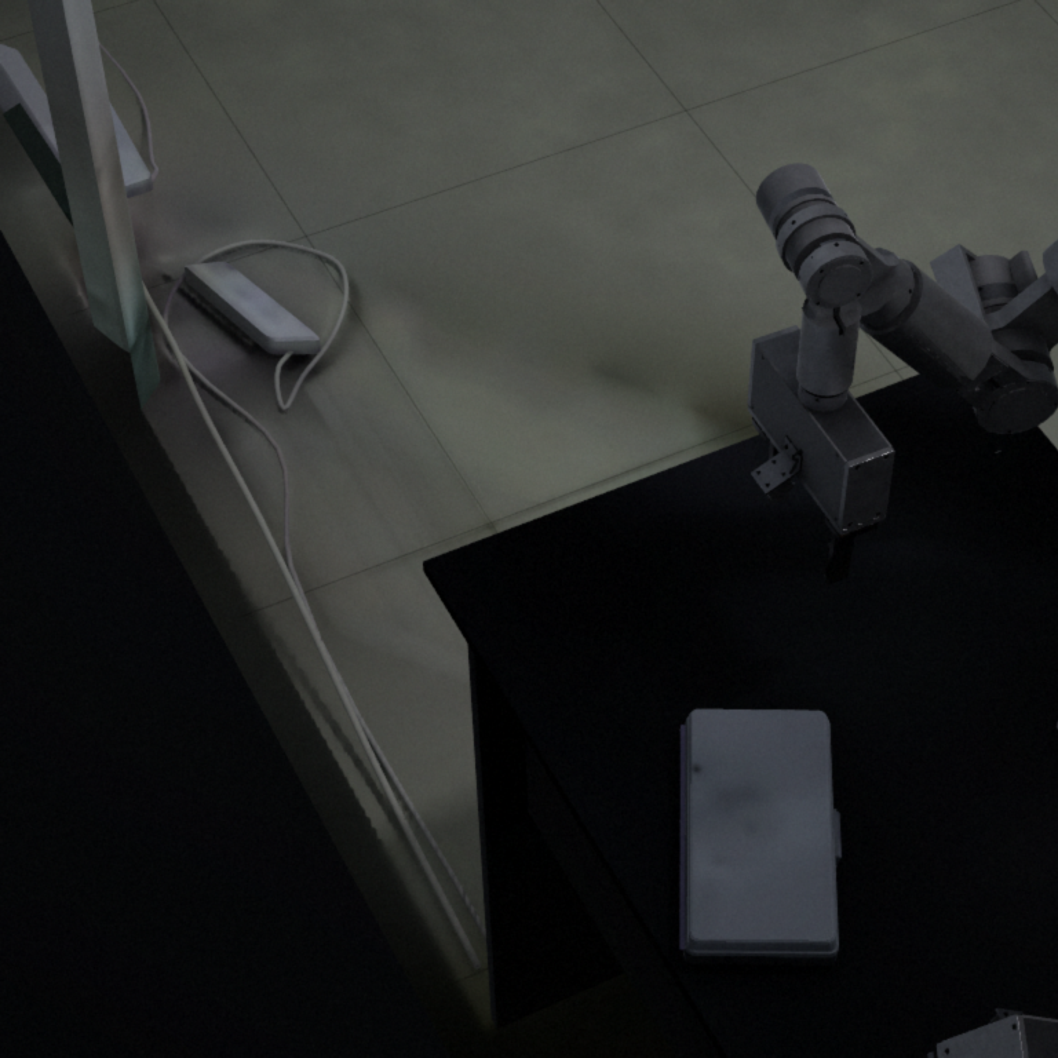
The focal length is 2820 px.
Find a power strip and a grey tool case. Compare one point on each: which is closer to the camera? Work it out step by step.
Power strip: at (216, 289), depth ≈ 381.7 cm
Grey tool case: at (750, 894), depth ≈ 232.1 cm
Compare the depths: 232.1 < 381.7
Answer: grey tool case
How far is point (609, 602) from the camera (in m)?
2.574
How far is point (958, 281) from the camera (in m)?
2.510
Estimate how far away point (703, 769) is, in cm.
240.5
